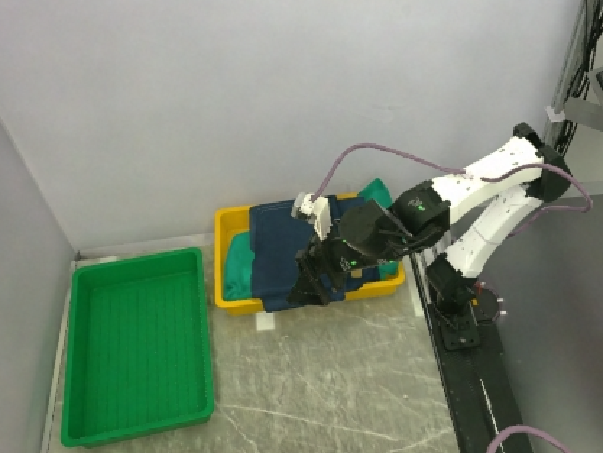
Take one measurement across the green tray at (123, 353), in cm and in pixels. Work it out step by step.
Real span ≈ 25.6 cm
Edge pixels: (66, 354), (209, 342)
Span in the image = √((209 - 66)² + (354 - 342)²) = 144 px
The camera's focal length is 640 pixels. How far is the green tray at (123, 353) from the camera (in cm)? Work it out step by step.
Depth = focal length × real span / span in the image = 640 × 25.6 / 144 = 113.8 cm
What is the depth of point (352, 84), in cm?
121.0
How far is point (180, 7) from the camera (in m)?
1.029
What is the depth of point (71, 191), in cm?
128.9
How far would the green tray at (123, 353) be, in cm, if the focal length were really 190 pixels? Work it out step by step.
Depth = focal length × real span / span in the image = 190 × 25.6 / 144 = 33.8 cm
